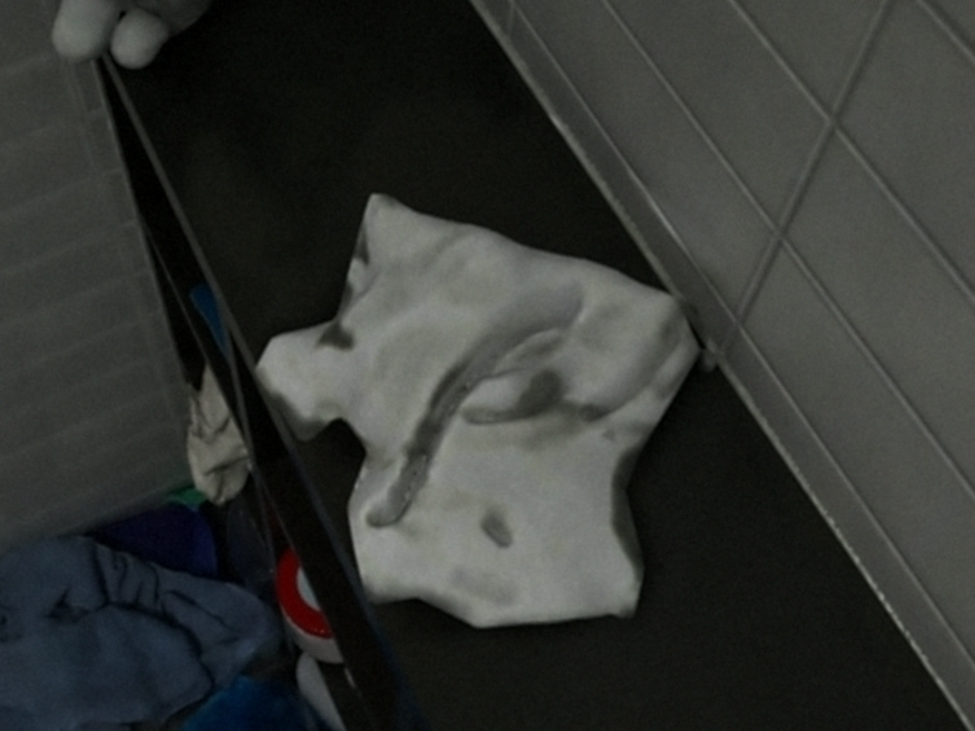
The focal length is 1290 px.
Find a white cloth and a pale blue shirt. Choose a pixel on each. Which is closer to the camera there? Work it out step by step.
White cloth: pixel (516, 365), depth ≈ 60.3 cm
Pale blue shirt: pixel (70, 648), depth ≈ 139.2 cm
Compare the depths: 60.3 < 139.2
Closer: white cloth
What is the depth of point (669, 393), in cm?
60.4
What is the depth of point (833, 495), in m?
0.589
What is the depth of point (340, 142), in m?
0.720
